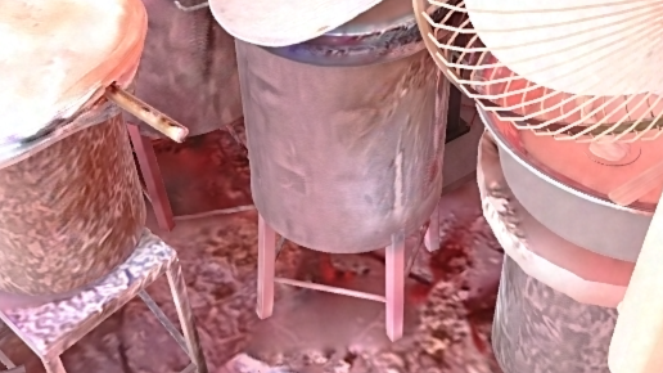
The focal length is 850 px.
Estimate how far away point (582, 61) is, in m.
0.81
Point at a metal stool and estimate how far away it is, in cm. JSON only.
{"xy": [53, 326], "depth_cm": 125.7}
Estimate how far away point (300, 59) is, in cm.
123.9
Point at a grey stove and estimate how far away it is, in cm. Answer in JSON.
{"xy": [346, 191], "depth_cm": 144.1}
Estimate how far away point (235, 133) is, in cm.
218.3
